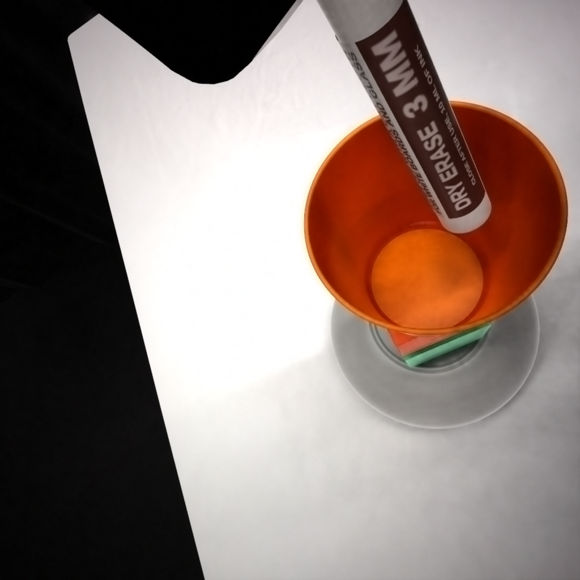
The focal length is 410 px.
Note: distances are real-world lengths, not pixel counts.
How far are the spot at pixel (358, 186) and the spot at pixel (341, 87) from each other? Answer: 35.1 centimeters.
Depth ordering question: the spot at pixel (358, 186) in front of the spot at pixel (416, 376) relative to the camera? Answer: Yes.
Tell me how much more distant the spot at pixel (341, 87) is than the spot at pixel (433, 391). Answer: 16.5 centimeters.
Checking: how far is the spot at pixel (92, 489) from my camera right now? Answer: 129.0 centimeters.
